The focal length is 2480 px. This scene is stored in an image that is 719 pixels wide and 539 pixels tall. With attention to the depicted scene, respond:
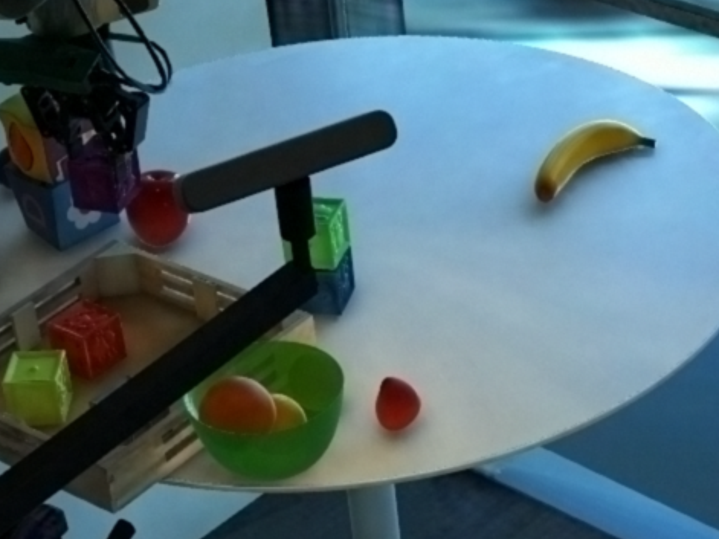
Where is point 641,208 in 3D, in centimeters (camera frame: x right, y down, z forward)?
(30.6, -6.6, 269.6)

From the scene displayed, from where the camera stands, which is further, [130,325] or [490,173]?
[490,173]

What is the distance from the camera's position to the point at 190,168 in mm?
2866

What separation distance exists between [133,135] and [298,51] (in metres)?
0.65

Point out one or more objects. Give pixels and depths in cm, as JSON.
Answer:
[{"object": "orange", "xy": [255, 406], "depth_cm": 228.3}, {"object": "light green block", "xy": [32, 388], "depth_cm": 243.3}, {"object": "purple block", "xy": [99, 193], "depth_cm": 253.0}, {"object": "yellow banana", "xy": [603, 141], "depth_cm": 277.4}, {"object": "red block", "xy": [87, 329], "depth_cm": 249.5}]

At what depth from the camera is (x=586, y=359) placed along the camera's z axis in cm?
246.5

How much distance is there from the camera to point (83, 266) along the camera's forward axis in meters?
2.60

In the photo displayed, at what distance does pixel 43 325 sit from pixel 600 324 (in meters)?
0.58

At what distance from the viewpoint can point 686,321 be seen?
250.5 cm

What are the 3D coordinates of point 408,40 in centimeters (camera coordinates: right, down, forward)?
(6.0, -28.3, 308.4)

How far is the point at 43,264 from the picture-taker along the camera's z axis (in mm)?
2719

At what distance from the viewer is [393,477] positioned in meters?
2.33

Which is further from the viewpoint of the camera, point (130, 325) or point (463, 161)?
point (463, 161)

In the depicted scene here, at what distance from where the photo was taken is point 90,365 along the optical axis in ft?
8.21

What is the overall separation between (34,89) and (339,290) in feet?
1.22

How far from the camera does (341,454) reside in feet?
7.78

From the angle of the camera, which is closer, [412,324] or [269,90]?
[412,324]

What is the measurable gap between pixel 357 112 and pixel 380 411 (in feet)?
2.14
